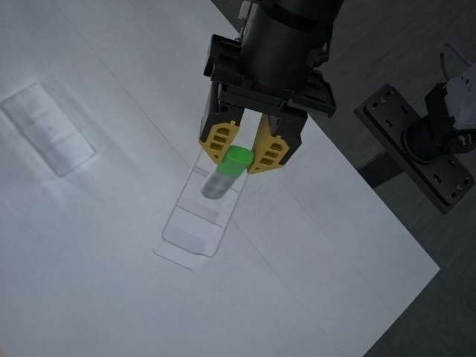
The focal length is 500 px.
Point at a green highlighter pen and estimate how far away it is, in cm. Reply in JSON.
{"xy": [208, 188], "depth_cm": 50.7}
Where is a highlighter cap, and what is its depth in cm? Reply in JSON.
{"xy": [235, 166], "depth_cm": 43.8}
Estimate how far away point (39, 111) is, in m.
0.637
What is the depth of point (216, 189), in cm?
50.3
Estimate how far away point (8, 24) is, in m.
0.661
